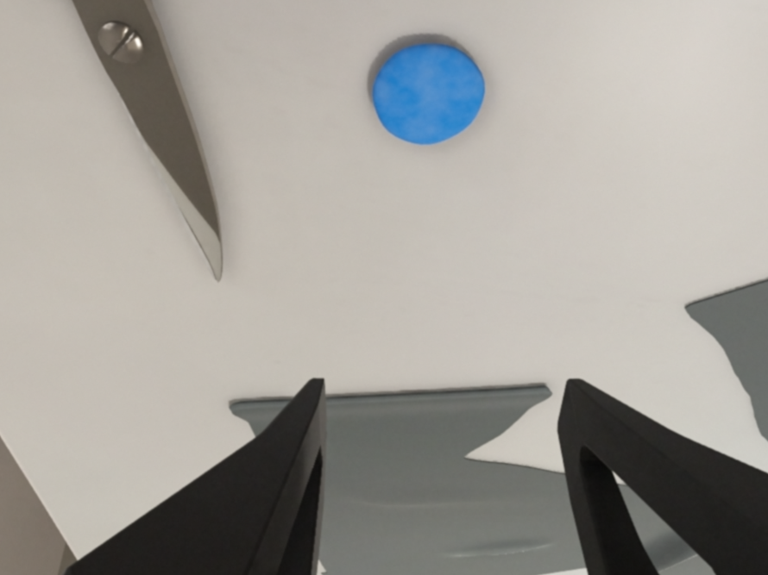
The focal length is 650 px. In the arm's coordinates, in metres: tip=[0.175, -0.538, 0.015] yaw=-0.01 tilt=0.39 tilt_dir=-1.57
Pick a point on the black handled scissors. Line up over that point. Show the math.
Black handled scissors: pixel (141, 75)
Where the gripper would land: (421, 115)
Offset right in the image ~ -0.079 m
Offset up in the image ~ 0.015 m
Image right, in the arm's axes = (cos(yaw), sin(yaw)) = (cos(-0.01), sin(-0.01)) = (1.000, -0.010)
Image up, in the arm's axes = (-sin(yaw), cos(yaw)) = (0.010, 1.000)
Move = offset right * image right + offset up * image up = -0.079 * (1.000, -0.010) + 0.015 * (0.010, 1.000) = (-0.079, 0.016) m
Target = tip + move = (0.175, -0.538) + (-0.079, 0.016) = (0.096, -0.522) m
Distance to move = sqrt((-0.079)**2 + 0.016**2) = 0.081 m
Lined up before the move (within 0.02 m)? 0.081 >= 0.02, so no
